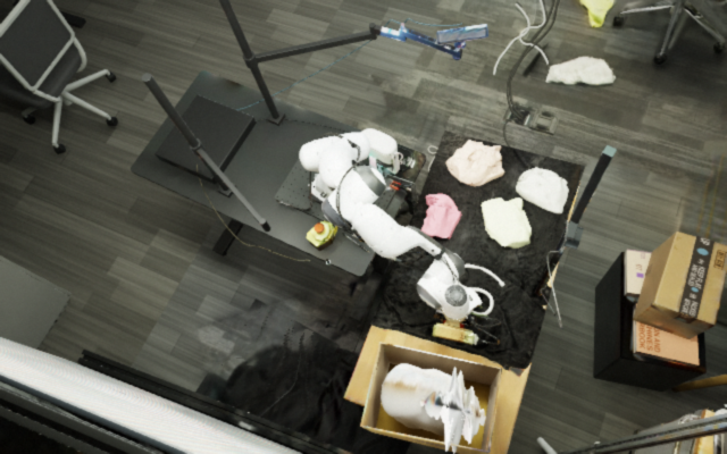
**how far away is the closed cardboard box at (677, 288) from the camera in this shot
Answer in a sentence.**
The image puts the closed cardboard box at (677, 288) at a depth of 2.25 m.

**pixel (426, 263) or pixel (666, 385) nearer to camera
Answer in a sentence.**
Pixel (426, 263) and pixel (666, 385) differ in depth, and the closer of them is pixel (426, 263).

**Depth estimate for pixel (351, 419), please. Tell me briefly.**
Pixel (351, 419) lies at roughly 2.99 m from the camera.

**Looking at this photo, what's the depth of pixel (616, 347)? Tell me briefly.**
The depth at pixel (616, 347) is 2.55 m.

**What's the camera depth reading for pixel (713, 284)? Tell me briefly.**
The depth of pixel (713, 284) is 2.25 m.

